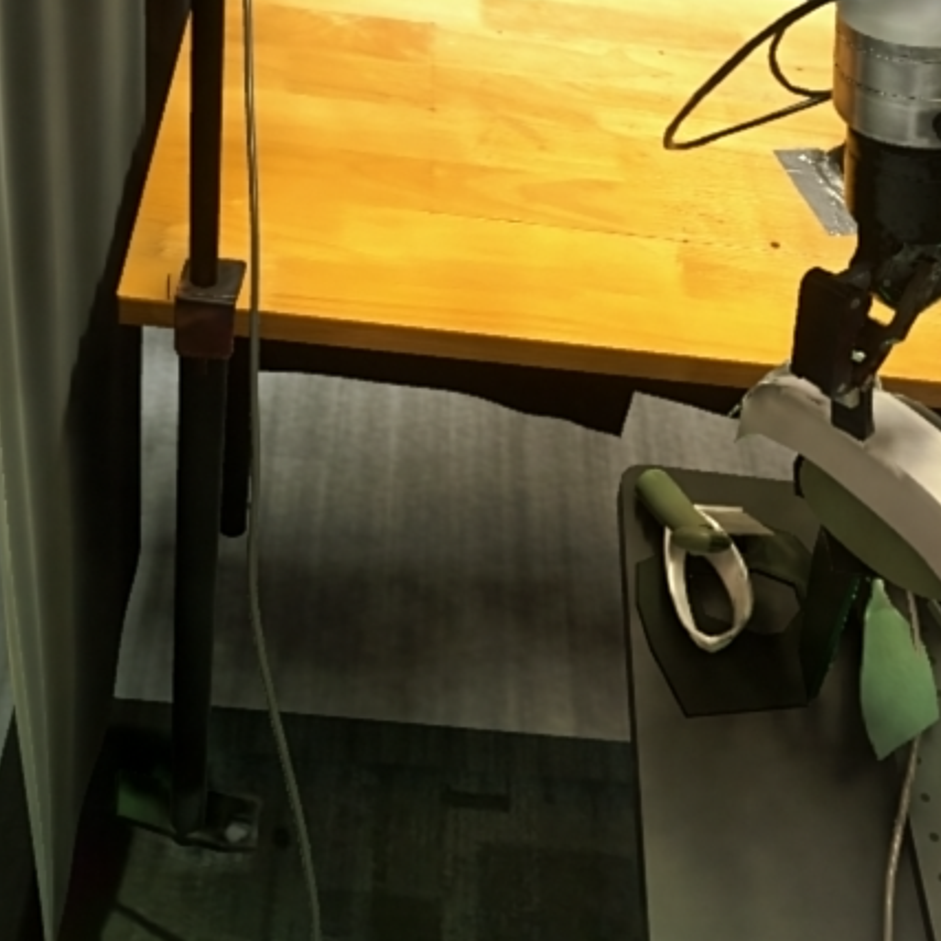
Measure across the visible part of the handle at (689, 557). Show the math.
Real size: about 4.6 cm
Endpoints: (665, 566), (733, 543)
Apparent size = sqrt((733 - 665)^2 + (566 - 543)^2) = 72 px
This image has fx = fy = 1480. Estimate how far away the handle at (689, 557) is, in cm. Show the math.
Depth = focal length * real size / apparent size = 1480 * 4.6 / 72 = 94.6 cm
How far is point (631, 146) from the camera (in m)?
1.312
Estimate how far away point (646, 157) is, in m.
1.303
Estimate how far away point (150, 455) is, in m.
2.138
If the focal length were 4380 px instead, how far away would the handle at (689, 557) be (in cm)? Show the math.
Depth = focal length * real size / apparent size = 4380 * 4.6 / 72 = 279.8 cm
